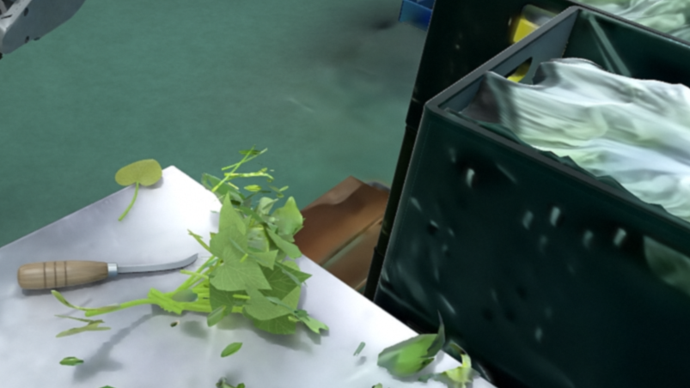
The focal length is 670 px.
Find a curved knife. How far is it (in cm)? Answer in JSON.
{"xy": [87, 274], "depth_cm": 69.2}
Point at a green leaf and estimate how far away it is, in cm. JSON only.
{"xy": [418, 346], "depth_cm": 68.7}
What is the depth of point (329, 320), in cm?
71.0
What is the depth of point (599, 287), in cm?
57.4
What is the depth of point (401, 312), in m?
0.74
